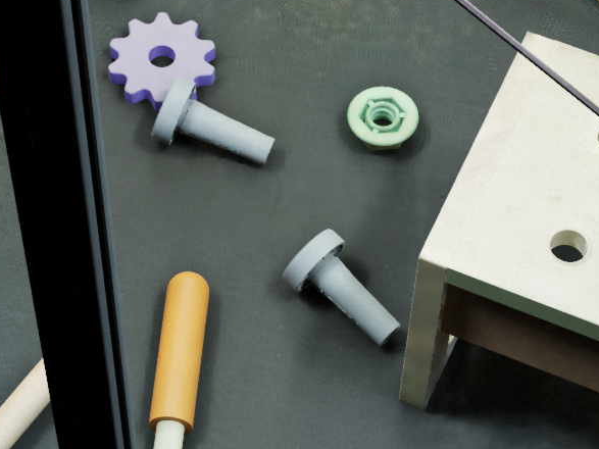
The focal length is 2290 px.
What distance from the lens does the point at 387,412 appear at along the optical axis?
1.042m

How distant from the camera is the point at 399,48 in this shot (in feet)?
3.775

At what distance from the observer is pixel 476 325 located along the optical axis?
0.973 meters

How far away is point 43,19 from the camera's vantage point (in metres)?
0.534

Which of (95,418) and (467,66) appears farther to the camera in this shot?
(467,66)

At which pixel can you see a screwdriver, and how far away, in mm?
(183, 381), 1027 mm

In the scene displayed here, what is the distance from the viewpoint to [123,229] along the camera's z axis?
1092 mm

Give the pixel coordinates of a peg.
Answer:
(180,94)

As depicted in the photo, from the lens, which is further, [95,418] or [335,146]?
[335,146]

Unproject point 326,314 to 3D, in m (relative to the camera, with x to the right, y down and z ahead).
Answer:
(0.012, 0.042, 1.069)

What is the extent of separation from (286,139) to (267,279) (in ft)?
0.262

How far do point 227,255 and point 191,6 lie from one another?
0.486 feet

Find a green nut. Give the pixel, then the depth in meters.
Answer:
(364, 113), 1.121 meters

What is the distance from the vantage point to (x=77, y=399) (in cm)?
70.8

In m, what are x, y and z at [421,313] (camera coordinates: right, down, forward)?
(0.052, 0.038, 0.973)

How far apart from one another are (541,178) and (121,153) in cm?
24.4

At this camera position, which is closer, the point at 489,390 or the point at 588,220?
the point at 588,220

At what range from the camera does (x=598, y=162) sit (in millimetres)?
963

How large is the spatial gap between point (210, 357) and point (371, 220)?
0.107 meters

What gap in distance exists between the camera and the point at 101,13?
3.801 ft
